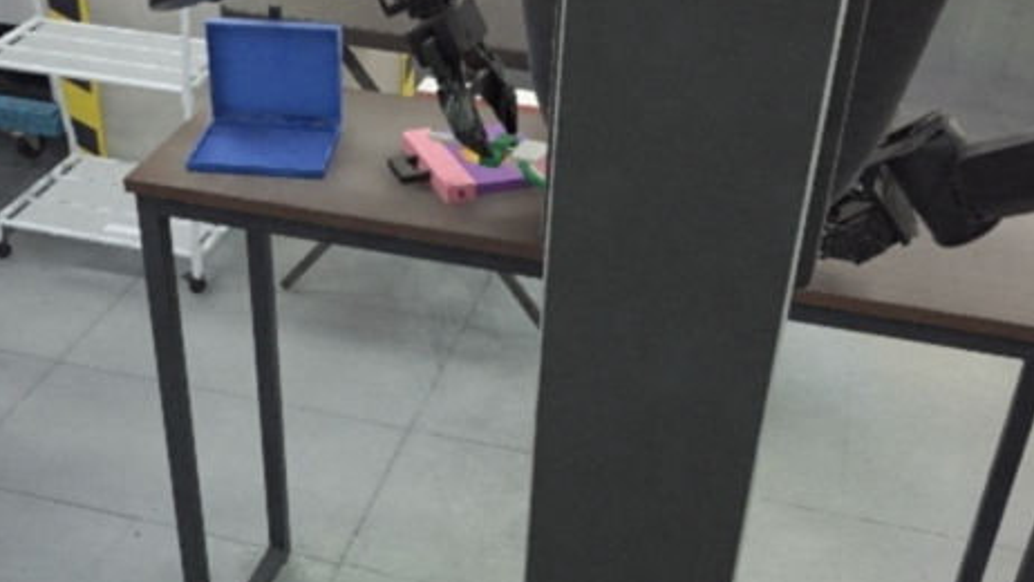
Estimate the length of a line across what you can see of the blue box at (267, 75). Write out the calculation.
True span ~ 22.3 cm
Edges: (261, 176), (273, 2)
Span in the image = sqrt((273 - 261)**2 + (176 - 2)**2) = 174 px
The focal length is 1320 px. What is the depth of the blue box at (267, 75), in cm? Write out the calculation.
Distance from the camera = focal length * true span / span in the image = 1320 * 22.3 / 174 = 169.2 cm
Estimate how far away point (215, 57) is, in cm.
165.7
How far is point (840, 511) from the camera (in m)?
2.455
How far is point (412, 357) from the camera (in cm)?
284.2
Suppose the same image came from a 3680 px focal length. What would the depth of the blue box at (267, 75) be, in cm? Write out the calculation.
Distance from the camera = focal length * true span / span in the image = 3680 * 22.3 / 174 = 471.6 cm
